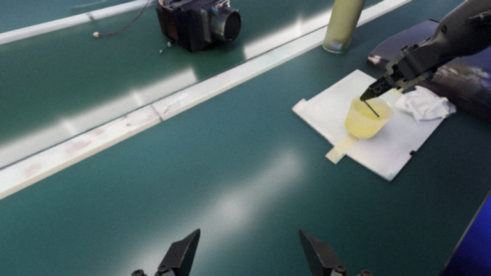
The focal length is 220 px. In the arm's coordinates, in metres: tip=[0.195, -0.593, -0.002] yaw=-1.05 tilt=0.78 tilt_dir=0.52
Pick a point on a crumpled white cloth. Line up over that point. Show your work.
Crumpled white cloth: pixel (439, 107)
Going straight down, the gripper lands at: (248, 249)
Offset right in the image: about 0.347 m
Offset up in the image: about 0.232 m
Image right, in the arm's axes = (cos(yaw), sin(yaw)) = (cos(-1.05), sin(-1.05)) = (0.498, -0.867)
Image up, in the arm's axes = (-sin(yaw), cos(yaw)) = (0.867, 0.498)
Move = offset right * image right + offset up * image up = 0.347 * (0.498, -0.867) + 0.232 * (0.867, 0.498) = (0.374, -0.185) m
Target = tip + move = (0.195, -0.593) + (0.374, -0.185) = (0.569, -0.778) m
Distance to move = sqrt(0.374^2 + (-0.185)^2) = 0.417 m
Lined up already (within 0.02 m)? 0.417 >= 0.02, so no
